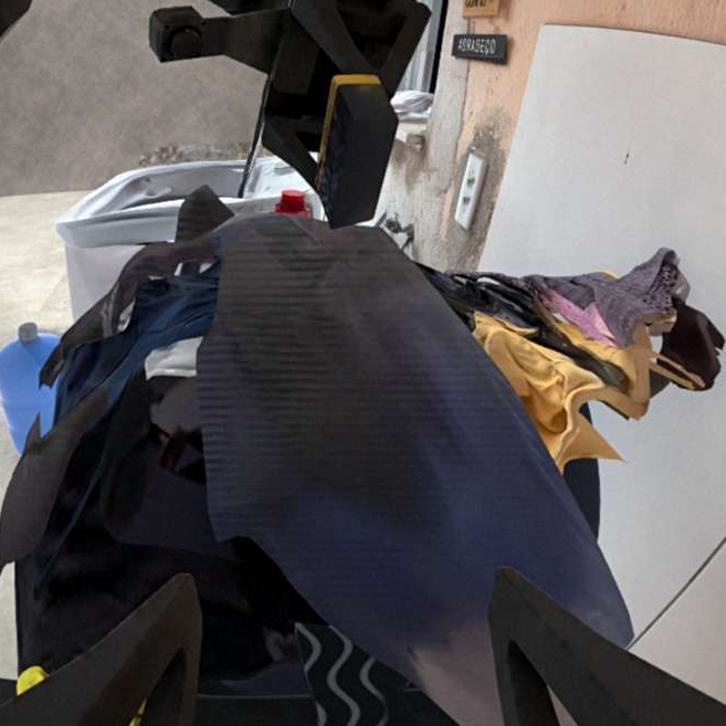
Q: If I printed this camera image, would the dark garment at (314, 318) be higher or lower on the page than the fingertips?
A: higher
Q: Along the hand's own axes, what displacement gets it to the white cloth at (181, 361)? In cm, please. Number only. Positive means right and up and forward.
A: (-10.7, -5.8, 27.8)
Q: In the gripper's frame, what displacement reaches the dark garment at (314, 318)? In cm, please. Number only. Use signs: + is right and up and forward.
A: (-1.3, -2.5, 26.4)
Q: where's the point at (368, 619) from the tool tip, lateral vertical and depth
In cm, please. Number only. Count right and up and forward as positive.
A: (1.5, -11.7, 9.9)
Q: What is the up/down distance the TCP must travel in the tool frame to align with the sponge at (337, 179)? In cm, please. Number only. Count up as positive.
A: 6.9
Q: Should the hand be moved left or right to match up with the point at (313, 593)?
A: left
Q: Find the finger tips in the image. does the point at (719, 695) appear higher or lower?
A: lower
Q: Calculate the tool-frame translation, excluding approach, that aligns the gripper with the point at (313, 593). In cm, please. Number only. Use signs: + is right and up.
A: (-1.2, -11.7)
